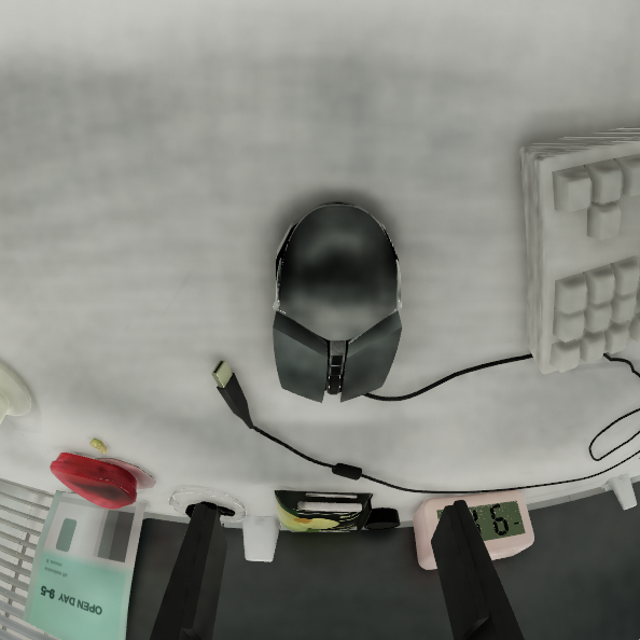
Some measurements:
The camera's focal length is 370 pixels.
**Which is closer: the black mouse cable near (223, 381), the red box near (113, 477)?**
black mouse cable

**What is the distance between the camera and the black computer mouse near (320, 264) in centimetres? No need to be exact. Leave out the unit.**
16

**Find the distance between the clear lid near (233, 499) and the camera. (Unit: centimetres) No need to be exact. Leave out the unit.**
36

**In terms of distance from the camera, does the surface at (552, 625) exceed the surface at (63, 548)? Answer yes or no.**
no

**Distance of the clear lid near (233, 499) relative to the black computer mouse near (320, 264) in centimetres? No need to be exact. Leave out the unit.**
31

**how far away is the surface at (561, 334) from the camera in this shot
(Unit: centimetres) No need to be exact. Leave out the unit.**
17

